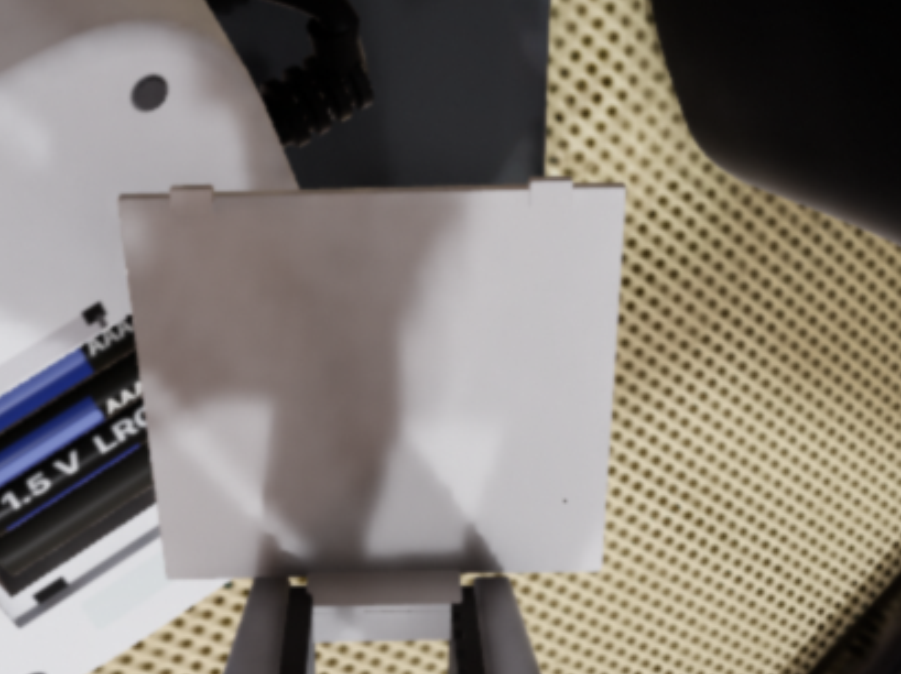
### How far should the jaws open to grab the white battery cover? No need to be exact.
5 centimetres.

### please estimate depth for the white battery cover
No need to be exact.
16 centimetres.

